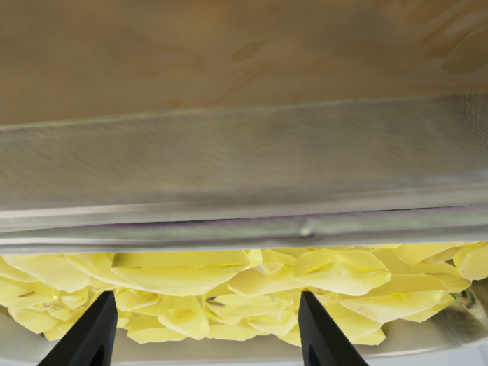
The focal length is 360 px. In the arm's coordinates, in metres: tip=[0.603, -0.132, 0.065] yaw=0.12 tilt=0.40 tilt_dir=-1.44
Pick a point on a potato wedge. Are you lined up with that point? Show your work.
Potato wedge: at (339, 266)
Where the gripper would land: (208, 285)
Offset right in the image ≈ 0.055 m
Offset up in the image ≈ -0.024 m, after correcting for the viewing angle (in raw pixels, the point is above the landing spot)
Image right, in the arm's axes = (cos(yaw), sin(yaw)) = (cos(0.12), sin(0.12)) = (0.993, 0.120)
Image up, in the arm's axes = (-sin(yaw), cos(yaw)) = (-0.120, 0.993)
Move = offset right * image right + offset up * image up = 0.055 * (0.993, 0.120) + (-0.024) * (-0.120, 0.993) = (0.057, -0.017) m
New position = tip + move = (0.603, -0.132) + (0.057, -0.017) = (0.660, -0.149) m
Distance to move = sqrt(0.057^2 + (-0.017)^2) = 0.059 m
Lined up (within 0.02 m)? 0.059 >= 0.02, so no
